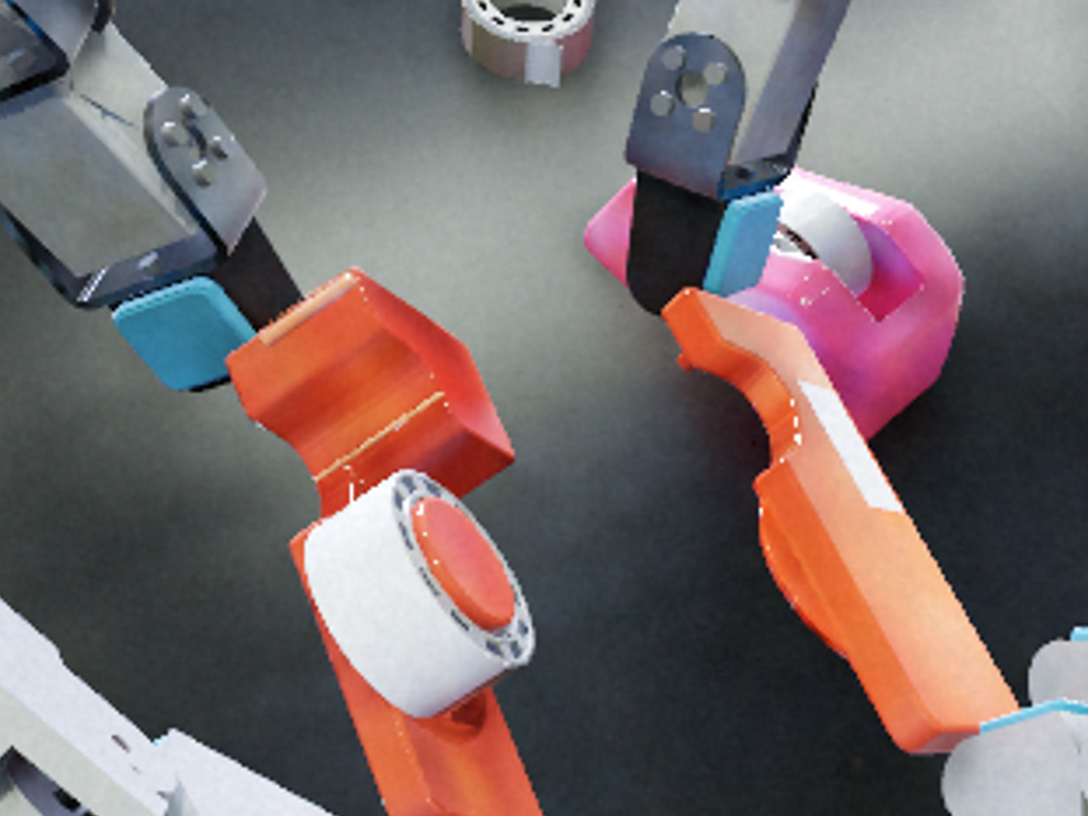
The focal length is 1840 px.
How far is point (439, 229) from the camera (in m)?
0.529
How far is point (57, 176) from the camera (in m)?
0.292
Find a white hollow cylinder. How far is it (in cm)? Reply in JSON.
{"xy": [407, 604], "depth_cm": 26.5}
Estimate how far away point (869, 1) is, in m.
0.606
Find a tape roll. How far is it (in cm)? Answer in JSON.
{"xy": [571, 19], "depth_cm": 55.9}
